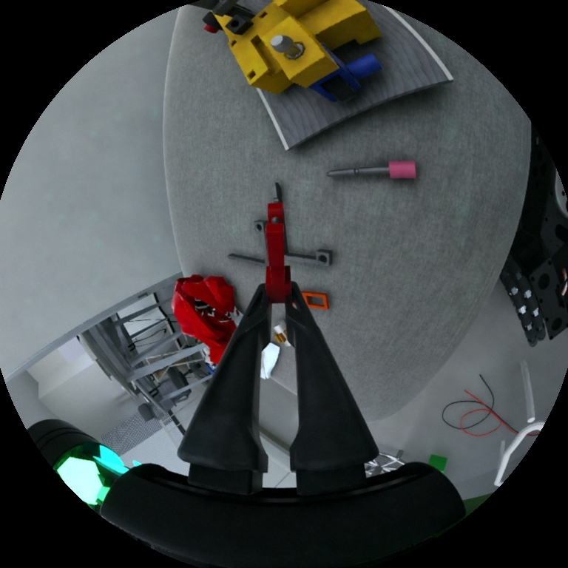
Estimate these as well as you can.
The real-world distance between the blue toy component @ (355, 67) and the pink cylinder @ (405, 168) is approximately 0.062 meters.
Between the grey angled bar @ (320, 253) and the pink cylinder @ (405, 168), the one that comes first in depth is the pink cylinder.
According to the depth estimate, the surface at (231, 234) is 0.211 meters from the camera.
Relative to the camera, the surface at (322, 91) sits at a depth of 0.066 meters.
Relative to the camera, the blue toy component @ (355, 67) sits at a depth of 0.053 meters.
